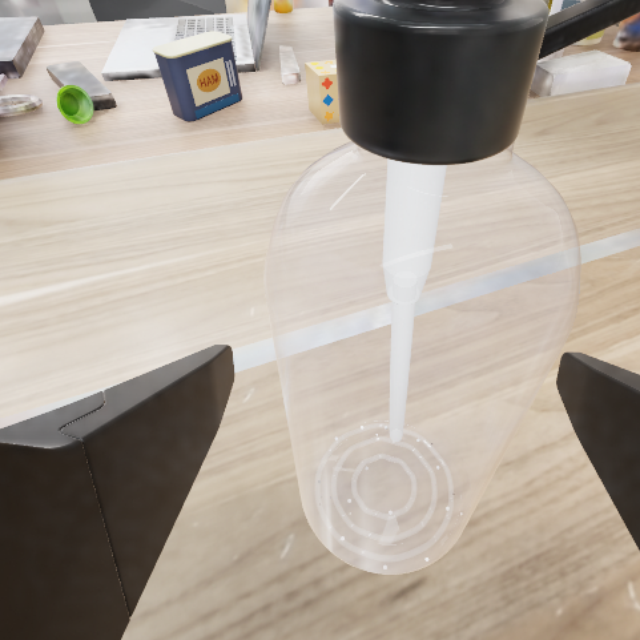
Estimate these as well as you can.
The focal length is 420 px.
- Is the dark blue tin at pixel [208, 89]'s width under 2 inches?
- no
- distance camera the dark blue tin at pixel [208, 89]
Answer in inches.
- It's about 21.3 inches away.
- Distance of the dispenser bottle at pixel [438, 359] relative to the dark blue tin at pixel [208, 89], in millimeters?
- They're about 591 millimeters apart.
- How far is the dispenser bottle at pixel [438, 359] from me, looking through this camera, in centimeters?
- Around 7.1 centimeters.
